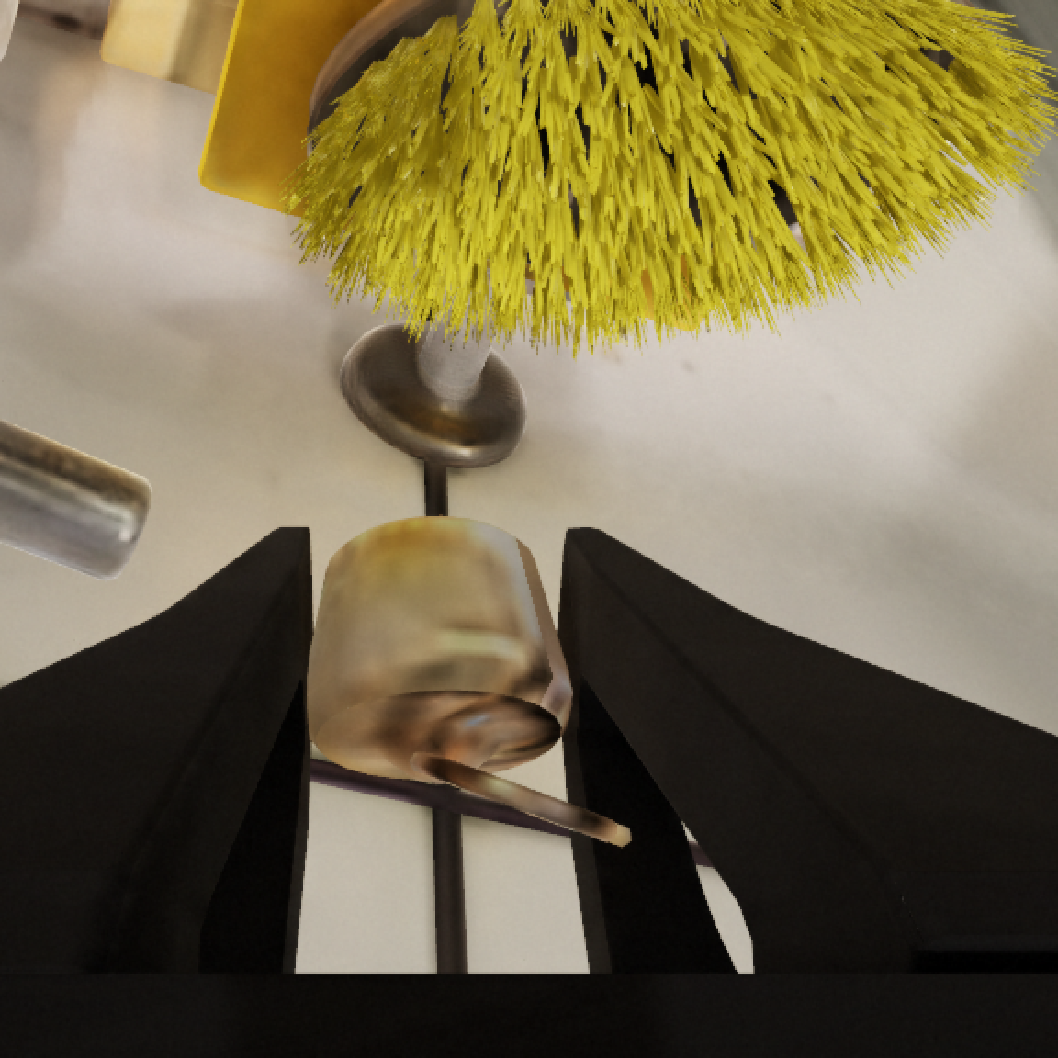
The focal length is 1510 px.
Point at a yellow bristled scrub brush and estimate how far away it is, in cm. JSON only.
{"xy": [533, 90], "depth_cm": 25.3}
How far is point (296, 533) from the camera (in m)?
0.124
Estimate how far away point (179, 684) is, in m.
0.080
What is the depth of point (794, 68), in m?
0.245
